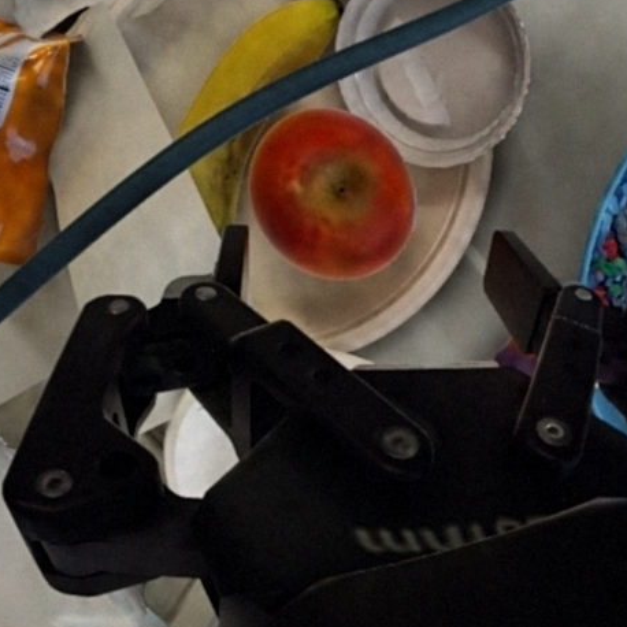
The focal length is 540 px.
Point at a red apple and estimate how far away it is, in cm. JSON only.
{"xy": [308, 175], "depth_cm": 19.6}
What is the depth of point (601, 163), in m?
0.218
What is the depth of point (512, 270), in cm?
14.0
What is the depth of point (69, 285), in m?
0.333
